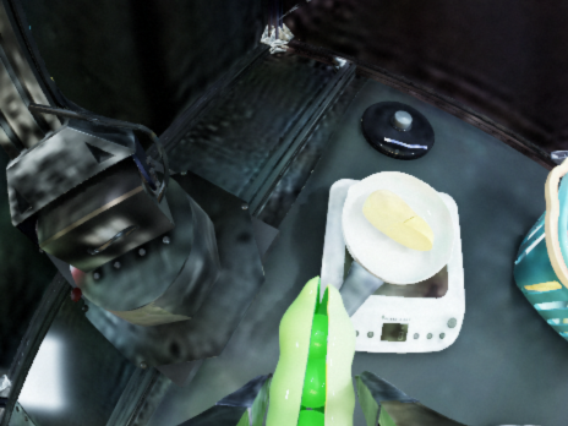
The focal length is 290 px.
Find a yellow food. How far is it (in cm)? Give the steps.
Location: (381, 208)
Edge pixels: (367, 197), (432, 245)
Size in the image = √((432 - 367)² + (245 - 197)²) = 81 px
Actual size ≈ 7.7 cm
Distance = focal length × actual size / size in the image = 290 × 7.7 / 81 = 27.6 cm
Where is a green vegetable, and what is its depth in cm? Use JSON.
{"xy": [306, 359], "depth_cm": 10.1}
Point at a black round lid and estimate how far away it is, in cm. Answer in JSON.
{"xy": [400, 138], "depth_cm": 38.7}
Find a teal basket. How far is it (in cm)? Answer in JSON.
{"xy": [555, 224], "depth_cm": 21.3}
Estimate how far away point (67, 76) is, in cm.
21.5
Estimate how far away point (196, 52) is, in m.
0.352
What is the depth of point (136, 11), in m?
0.233
